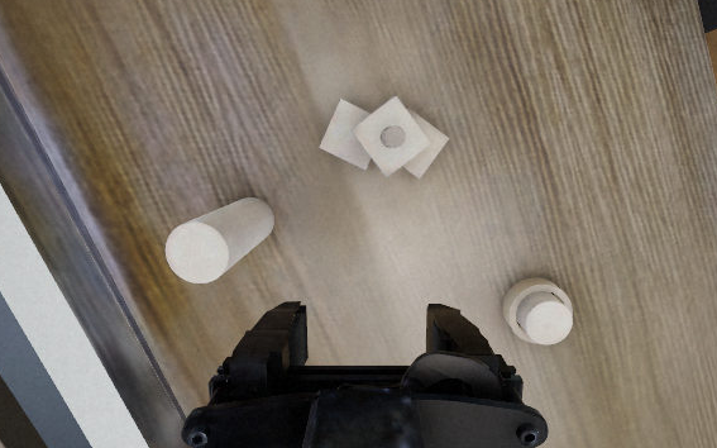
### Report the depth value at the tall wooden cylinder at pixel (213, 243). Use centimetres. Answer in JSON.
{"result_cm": 20.2}

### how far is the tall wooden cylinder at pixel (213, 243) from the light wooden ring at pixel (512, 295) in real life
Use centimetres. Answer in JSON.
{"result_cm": 19.0}

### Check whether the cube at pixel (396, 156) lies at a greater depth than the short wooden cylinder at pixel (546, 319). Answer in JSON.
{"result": false}

